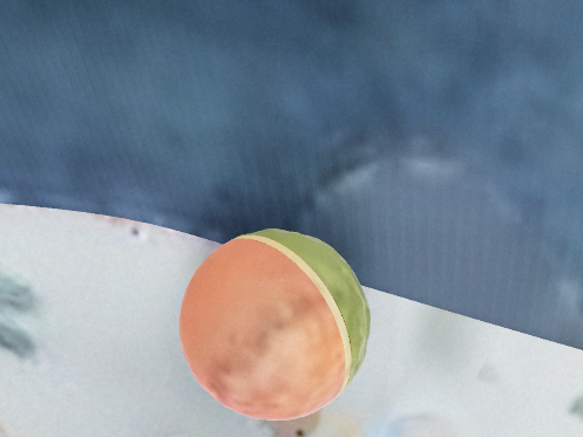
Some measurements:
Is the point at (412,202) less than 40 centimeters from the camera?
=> yes
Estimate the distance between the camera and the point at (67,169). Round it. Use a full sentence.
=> From the lens, the point at (67,169) is about 19 centimeters away.
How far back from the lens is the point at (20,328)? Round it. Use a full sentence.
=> The estimated depth of the point at (20,328) from the camera is 20 centimeters.
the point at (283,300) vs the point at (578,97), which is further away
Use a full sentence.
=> Looking at the point at (283,300) and the point at (578,97), the one further back is the point at (578,97).
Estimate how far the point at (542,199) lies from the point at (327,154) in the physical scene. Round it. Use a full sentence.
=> The point at (327,154) and the point at (542,199) are 6 centimeters apart.
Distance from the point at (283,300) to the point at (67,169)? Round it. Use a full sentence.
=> The Euclidean distance from the point at (67,169) to the point at (283,300) measures 8 centimeters.
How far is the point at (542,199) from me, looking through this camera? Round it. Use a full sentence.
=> Relative to the camera, the point at (542,199) sits at a depth of 19 centimeters.
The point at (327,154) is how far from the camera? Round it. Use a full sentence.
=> Measured from the camera, the point at (327,154) is 18 centimeters away.
